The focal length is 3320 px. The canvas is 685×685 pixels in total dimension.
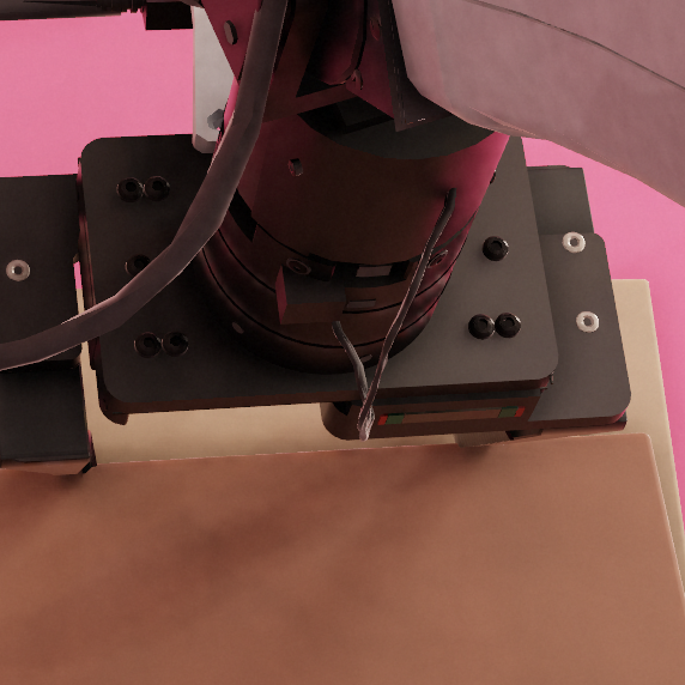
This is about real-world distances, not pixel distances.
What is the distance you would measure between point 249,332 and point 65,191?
0.220 ft

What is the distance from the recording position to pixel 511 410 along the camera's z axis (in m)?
0.747

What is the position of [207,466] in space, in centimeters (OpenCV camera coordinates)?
(-3.3, 3.0, 81.1)

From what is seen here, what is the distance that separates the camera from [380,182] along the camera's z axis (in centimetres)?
64.6

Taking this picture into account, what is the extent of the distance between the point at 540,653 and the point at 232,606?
0.075 metres

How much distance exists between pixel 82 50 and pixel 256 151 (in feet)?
0.879

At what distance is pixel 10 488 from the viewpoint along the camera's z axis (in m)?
0.800

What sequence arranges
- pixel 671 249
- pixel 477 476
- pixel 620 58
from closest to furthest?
pixel 620 58 → pixel 477 476 → pixel 671 249

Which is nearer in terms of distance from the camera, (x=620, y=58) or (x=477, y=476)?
(x=620, y=58)

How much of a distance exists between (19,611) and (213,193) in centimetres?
21.9

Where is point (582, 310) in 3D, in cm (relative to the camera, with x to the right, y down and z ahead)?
(5.5, -0.7, 76.9)

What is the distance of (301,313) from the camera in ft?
2.262

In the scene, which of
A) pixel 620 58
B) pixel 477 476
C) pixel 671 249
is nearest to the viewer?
pixel 620 58

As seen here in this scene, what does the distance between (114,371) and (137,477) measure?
8.8 centimetres

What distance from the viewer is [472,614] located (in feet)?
2.639

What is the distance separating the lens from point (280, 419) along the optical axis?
2.757 feet

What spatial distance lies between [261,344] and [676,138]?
236 mm

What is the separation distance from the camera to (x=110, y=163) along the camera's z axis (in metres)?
0.743

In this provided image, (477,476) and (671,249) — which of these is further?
(671,249)

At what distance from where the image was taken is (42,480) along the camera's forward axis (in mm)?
802

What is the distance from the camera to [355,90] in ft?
1.938

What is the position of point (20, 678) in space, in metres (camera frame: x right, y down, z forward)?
(-0.075, 0.079, 0.777)
